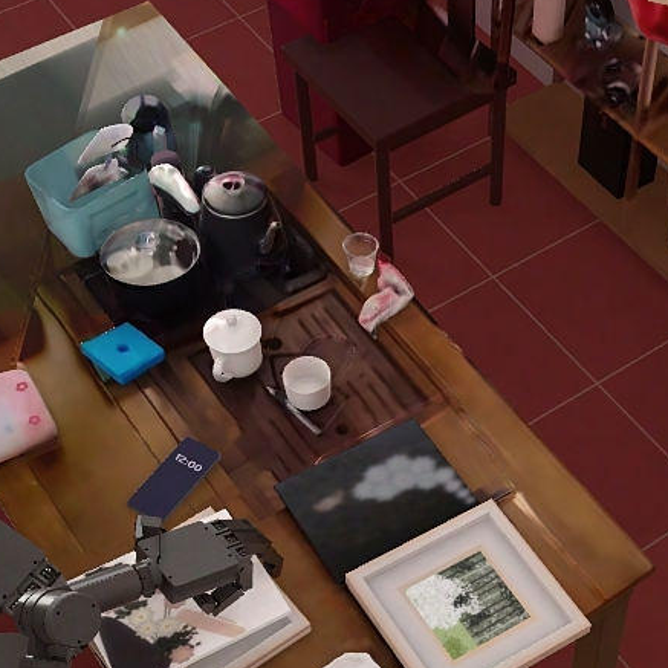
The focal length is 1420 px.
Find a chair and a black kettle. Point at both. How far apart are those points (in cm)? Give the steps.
Chair: pixel (415, 83), depth: about 322.8 cm
Black kettle: pixel (254, 254), depth: about 245.8 cm
Difference in the image plane: about 52.6 cm
Depth difference = 322.8 - 245.8 = 77.0 cm
Straight-line distance = sqrt(difference in the image plane^2 + depth difference^2) = sqrt(52.6^2 + 77.0^2) = 93.3 cm
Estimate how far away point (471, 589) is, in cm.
208.4
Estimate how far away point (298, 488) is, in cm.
217.9
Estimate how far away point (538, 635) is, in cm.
204.5
